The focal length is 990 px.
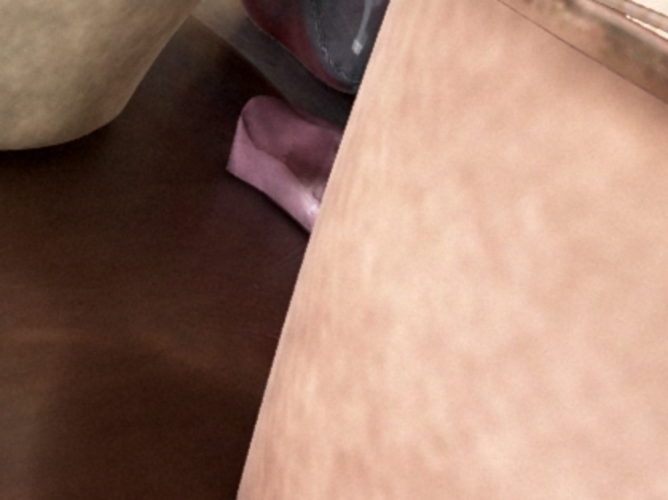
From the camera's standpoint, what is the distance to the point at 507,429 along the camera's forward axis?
0.601 feet

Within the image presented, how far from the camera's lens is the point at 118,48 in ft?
1.327

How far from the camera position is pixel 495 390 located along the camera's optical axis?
183 mm

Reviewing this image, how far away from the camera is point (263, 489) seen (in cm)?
25.5

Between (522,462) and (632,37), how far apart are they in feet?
0.250

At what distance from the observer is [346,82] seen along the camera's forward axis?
742 millimetres

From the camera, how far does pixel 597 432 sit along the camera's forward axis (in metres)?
0.174

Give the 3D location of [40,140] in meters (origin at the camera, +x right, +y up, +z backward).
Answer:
(-0.127, 0.047, -0.414)

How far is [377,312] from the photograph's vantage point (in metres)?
0.205

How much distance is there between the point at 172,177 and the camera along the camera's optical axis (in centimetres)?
48.4

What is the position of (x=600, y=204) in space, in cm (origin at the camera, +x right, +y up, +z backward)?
(4.1, 0.7, -16.5)

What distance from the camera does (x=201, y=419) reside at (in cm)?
32.6

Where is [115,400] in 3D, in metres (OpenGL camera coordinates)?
(-0.070, -0.048, -0.311)
